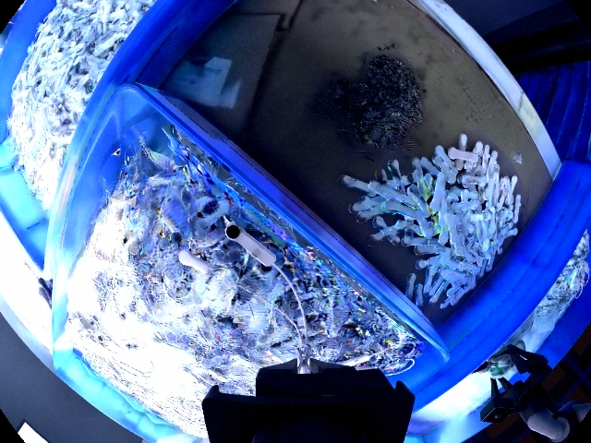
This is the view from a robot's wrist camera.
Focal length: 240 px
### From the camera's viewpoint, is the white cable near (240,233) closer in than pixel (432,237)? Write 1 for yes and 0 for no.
1

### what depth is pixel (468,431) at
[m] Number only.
0.31

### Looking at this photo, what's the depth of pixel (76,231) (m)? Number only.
0.18

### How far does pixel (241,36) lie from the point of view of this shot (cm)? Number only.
18

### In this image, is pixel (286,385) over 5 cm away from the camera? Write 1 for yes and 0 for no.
1

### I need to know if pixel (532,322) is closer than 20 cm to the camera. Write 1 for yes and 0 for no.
0

